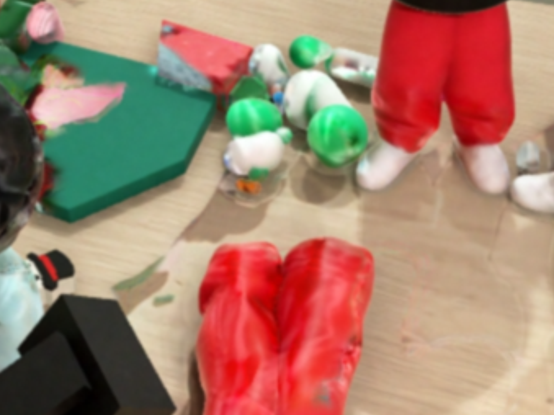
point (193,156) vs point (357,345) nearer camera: point (357,345)
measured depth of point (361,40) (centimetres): 78.2
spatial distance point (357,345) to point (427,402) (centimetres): 4.3
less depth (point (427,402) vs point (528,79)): point (427,402)
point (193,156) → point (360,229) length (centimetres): 9.7
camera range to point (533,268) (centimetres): 65.0
